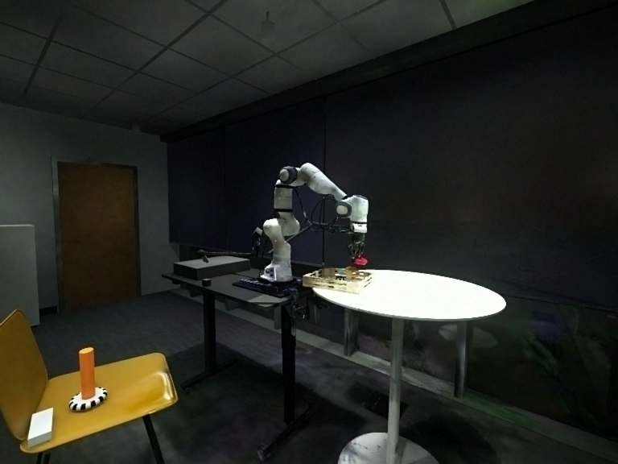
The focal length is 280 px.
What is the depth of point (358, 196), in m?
1.422
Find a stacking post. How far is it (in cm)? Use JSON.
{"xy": [87, 354], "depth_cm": 96.0}
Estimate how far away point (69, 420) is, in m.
0.904
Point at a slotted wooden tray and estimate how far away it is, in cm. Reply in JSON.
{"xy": [356, 283], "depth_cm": 128.8}
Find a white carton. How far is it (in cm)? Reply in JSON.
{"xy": [45, 420], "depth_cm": 86.5}
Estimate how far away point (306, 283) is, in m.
1.408
